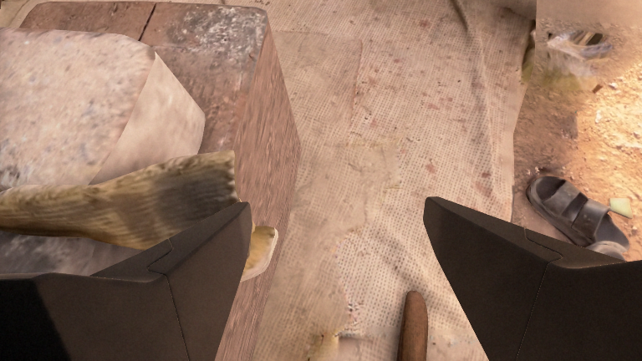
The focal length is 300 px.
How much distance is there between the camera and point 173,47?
0.869 ft

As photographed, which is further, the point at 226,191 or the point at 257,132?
the point at 257,132

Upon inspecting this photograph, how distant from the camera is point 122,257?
0.174 metres

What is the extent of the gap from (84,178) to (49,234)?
0.034 m

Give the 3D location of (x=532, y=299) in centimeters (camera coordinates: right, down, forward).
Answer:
(4.3, 2.4, 6.2)

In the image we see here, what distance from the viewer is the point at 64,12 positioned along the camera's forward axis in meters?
0.296

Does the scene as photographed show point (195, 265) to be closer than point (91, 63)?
Yes

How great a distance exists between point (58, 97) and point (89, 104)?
0.067 ft

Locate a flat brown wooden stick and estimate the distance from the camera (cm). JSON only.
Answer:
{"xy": [409, 327], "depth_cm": 39.8}

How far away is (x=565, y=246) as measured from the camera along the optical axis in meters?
0.064

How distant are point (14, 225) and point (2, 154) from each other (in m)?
0.042

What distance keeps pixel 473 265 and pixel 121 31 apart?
0.339 metres

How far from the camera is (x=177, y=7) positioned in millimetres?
281

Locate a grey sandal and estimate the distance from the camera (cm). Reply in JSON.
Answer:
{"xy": [567, 200], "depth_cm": 81.0}

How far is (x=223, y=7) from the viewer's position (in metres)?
0.277

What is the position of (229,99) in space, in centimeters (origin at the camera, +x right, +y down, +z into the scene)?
(-7.3, -6.5, 24.0)

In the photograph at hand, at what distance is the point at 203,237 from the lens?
7.3 centimetres

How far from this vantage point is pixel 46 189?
0.443 ft

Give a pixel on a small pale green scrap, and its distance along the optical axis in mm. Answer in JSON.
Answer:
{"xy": [625, 211], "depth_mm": 838}

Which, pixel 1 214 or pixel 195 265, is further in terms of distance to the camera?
pixel 1 214
